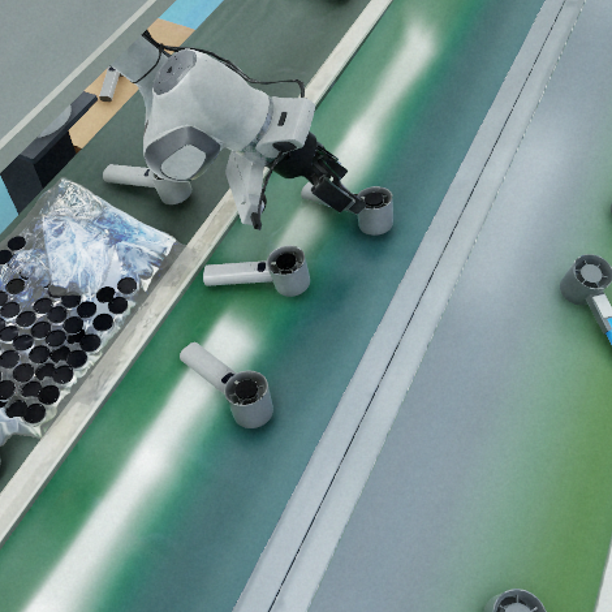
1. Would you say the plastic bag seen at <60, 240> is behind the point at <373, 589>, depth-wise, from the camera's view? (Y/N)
Y
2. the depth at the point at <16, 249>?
113 centimetres
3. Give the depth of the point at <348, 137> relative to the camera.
130 centimetres
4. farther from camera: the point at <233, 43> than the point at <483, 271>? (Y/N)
Y
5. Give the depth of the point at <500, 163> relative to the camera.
125 centimetres
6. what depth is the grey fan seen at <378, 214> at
111 centimetres
